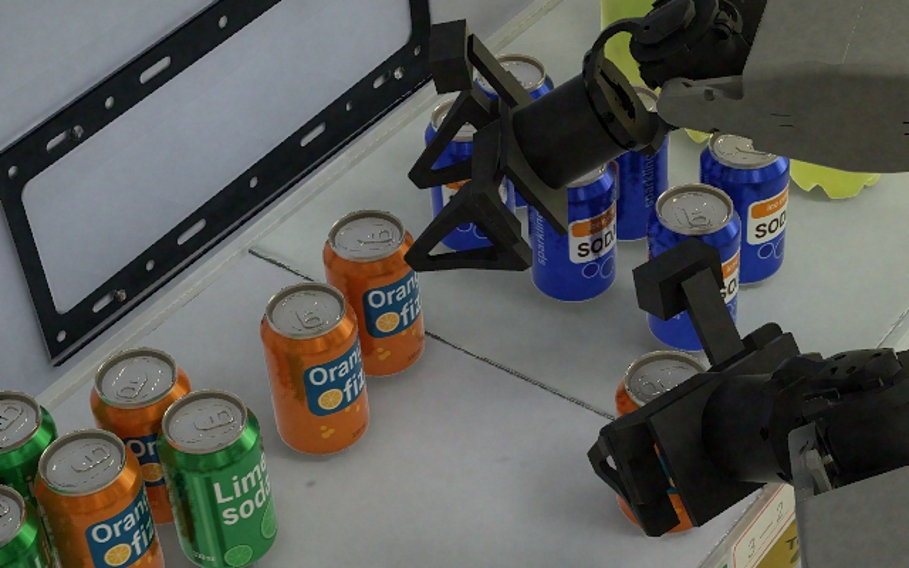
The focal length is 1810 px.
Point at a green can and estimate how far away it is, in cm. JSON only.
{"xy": [191, 443], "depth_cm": 112.3}
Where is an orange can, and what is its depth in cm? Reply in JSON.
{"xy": [307, 391], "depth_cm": 121.3}
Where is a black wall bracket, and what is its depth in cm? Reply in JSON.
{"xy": [30, 146], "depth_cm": 127.1}
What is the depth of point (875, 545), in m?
0.785
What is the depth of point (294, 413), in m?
1.231
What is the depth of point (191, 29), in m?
1.361
